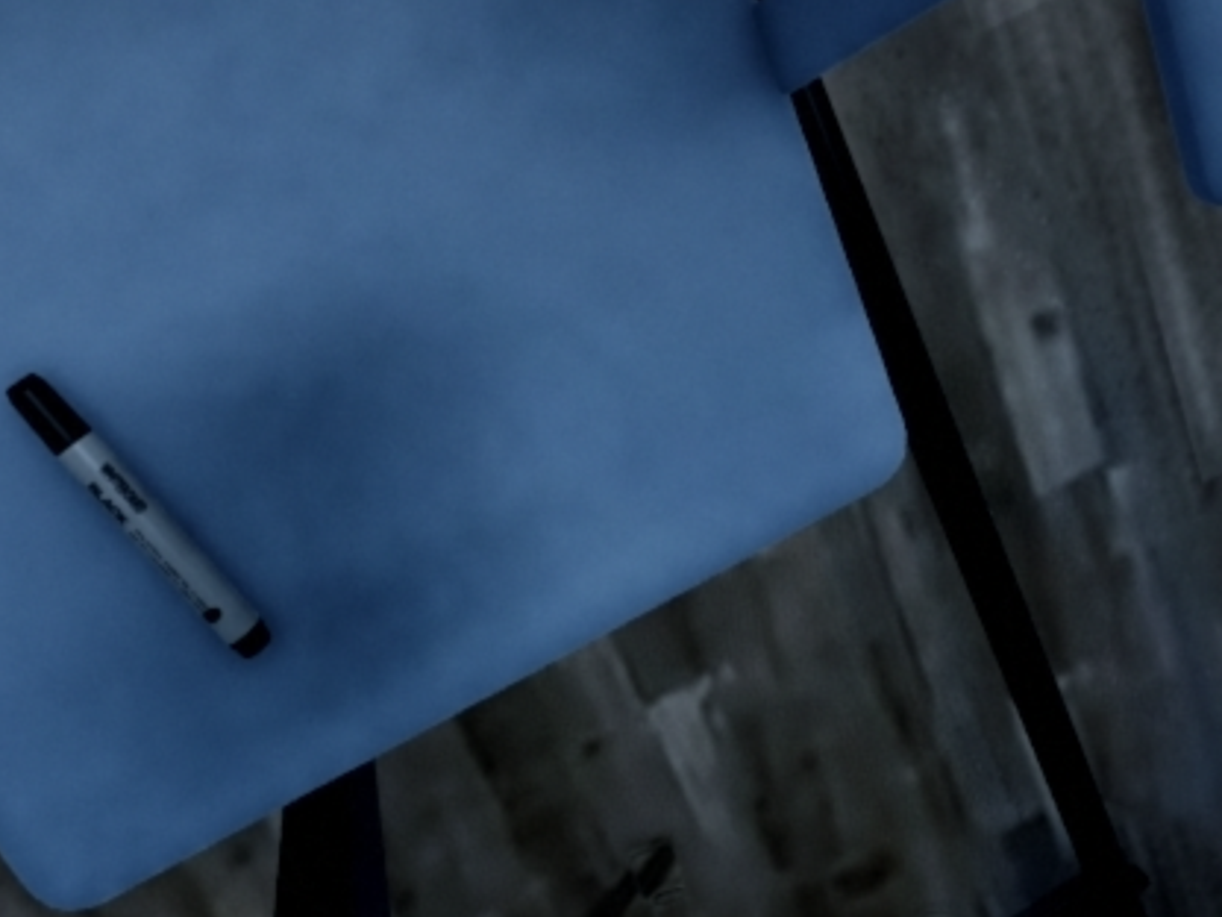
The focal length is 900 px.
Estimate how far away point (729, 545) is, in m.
0.423
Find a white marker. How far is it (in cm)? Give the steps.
Location: (160, 551)
Edges: (74, 443), (261, 650)
Size in pixels = √((261 − 74)² + (650 − 443)²) = 279 px
Physical size ≈ 11.0 cm
Distance = focal length × physical size ÷ size in pixels = 900 × 11.0 ÷ 279 = 35.5 cm
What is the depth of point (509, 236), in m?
0.375
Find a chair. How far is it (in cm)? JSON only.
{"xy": [318, 110], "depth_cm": 35.2}
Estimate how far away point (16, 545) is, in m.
0.362
